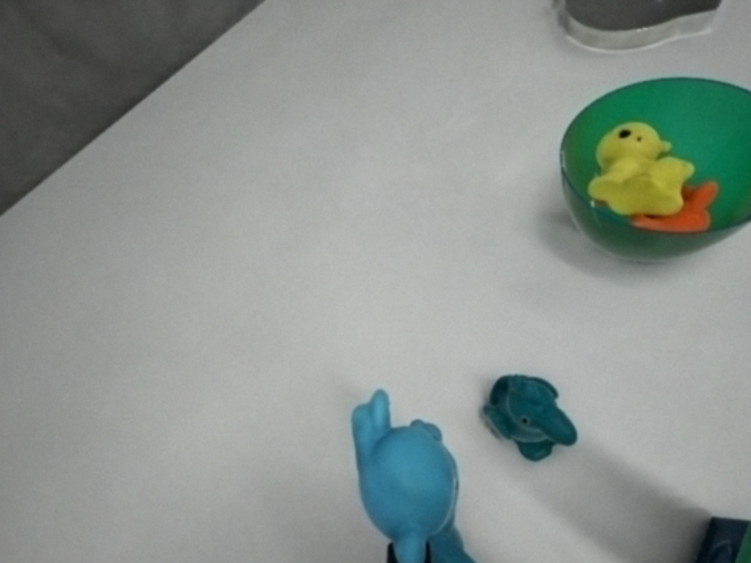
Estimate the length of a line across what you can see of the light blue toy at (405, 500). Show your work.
Physical span ≈ 3.8 cm
Edge pixels: (367, 516), (458, 479)
Span in pixels = √((458 − 367)² + (516 − 479)²) = 98 px
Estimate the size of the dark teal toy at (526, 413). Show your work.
Physical span ≈ 6.5 cm
Edge pixels: (507, 375), (547, 456)
Span in pixels = √((547 − 507)² + (456 − 375)²) = 90 px
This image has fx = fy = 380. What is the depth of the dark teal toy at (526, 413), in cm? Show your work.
Distance = focal length × physical span / span in pixels = 380 × 6.5 / 90 = 27.4 cm
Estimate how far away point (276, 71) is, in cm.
61.0
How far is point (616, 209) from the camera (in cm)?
30.7
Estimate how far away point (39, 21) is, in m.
0.544
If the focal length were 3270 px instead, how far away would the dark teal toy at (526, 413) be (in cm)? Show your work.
Distance = focal length × physical span / span in pixels = 3270 × 6.5 / 90 = 236.2 cm
